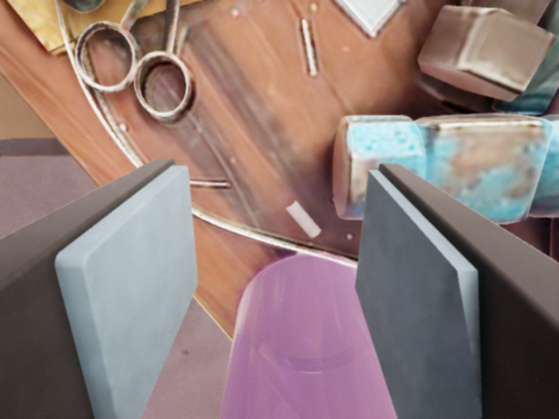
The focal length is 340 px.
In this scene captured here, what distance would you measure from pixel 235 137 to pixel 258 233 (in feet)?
0.156

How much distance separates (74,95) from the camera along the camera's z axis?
144 millimetres

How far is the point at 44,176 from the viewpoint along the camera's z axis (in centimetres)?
49.9

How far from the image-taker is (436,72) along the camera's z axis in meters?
0.125

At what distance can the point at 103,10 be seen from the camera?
131 millimetres

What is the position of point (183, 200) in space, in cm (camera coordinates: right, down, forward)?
(-1.9, -0.2, 6.6)

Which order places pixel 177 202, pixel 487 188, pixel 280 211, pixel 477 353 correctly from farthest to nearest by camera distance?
pixel 280 211 → pixel 487 188 → pixel 177 202 → pixel 477 353

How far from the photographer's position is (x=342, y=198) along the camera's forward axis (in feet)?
0.412

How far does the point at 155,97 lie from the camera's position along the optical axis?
0.471 ft

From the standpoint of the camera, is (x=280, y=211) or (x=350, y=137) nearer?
(x=350, y=137)

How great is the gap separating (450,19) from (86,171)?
15.9 cm

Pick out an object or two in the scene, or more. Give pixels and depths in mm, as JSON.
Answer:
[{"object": "small white strip", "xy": [300, 217], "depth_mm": 159}, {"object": "metal scissors", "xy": [175, 4], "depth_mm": 127}]

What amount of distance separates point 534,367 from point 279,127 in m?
0.132

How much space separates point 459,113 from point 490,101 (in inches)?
0.50

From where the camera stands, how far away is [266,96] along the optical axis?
0.143m

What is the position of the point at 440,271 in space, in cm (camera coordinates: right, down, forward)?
(1.7, 0.7, 3.6)

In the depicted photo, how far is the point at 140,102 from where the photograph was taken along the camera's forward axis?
14.4cm
